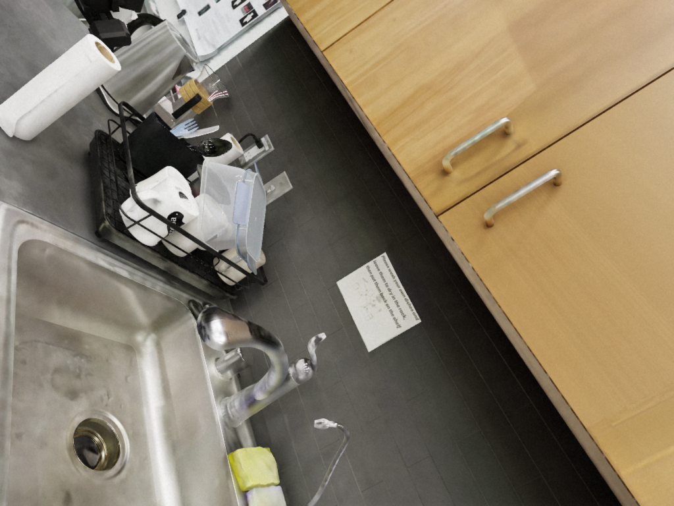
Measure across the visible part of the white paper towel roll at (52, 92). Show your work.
Real size ≈ 21.3 cm
Endpoints: (5, 131), (108, 48)
Apparent size = √((108 − 5)² + (131 − 48)²) = 132 px
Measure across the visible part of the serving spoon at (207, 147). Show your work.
Real size ≈ 9.0 cm
Endpoints: (189, 147), (231, 147)
Apparent size = 231 − 189 = 42 px
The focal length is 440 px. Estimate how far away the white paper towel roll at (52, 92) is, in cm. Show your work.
Depth = focal length × real size / apparent size = 440 × 21.3 / 132 = 71.0 cm
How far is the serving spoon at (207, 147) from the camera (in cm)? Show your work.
Depth = focal length × real size / apparent size = 440 × 9.0 / 42 = 94.3 cm
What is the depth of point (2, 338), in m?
0.516
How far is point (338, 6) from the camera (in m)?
0.902
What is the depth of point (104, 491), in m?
0.678
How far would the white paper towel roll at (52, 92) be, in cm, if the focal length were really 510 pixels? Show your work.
Depth = focal length × real size / apparent size = 510 × 21.3 / 132 = 82.3 cm
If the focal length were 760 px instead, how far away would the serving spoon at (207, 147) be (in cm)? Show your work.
Depth = focal length × real size / apparent size = 760 × 9.0 / 42 = 162.9 cm
